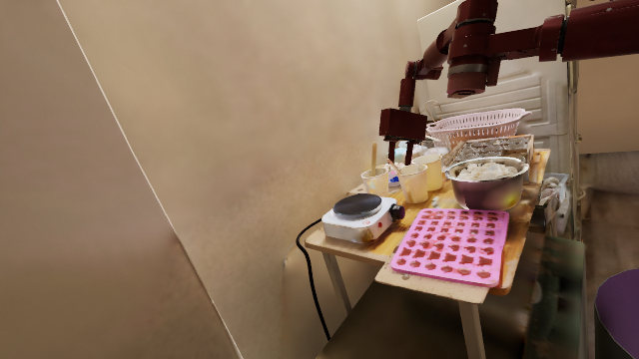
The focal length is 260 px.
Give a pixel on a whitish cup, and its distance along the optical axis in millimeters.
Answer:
(414,179), 674 millimeters

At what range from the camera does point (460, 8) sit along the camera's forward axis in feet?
1.56

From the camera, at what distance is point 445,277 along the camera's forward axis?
409 mm

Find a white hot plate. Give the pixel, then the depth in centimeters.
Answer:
(356,217), 60.3 centimeters

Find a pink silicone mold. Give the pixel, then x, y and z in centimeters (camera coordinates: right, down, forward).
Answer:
(475, 232), at (29.5, 10.1, 49.3)

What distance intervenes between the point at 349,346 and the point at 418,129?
2.200 feet

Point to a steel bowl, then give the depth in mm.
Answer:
[506,197], 532 mm

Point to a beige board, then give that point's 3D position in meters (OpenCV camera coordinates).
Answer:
(470,297), at (0.214, 0.168, 0.369)

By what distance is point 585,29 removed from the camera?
1.193ft

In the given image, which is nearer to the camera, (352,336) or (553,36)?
(553,36)

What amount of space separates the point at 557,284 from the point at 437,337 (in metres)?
0.35

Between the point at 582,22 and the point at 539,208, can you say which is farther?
the point at 539,208

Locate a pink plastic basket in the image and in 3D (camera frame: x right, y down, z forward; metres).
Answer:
(510, 122), at (0.615, -0.185, 0.839)

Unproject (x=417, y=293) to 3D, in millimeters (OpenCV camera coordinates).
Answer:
(283, 329, 750)

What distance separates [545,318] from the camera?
0.61 meters

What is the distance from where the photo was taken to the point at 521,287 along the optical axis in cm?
69.1

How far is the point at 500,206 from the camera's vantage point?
1.773 ft

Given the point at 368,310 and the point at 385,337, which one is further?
the point at 368,310

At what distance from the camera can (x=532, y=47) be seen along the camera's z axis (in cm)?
41.5

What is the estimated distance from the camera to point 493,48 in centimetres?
44.7

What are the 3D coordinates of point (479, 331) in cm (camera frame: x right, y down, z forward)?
(30.0, 28.5, 48.9)

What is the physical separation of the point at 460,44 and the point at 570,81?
788 millimetres

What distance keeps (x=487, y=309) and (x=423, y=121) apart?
0.57 meters
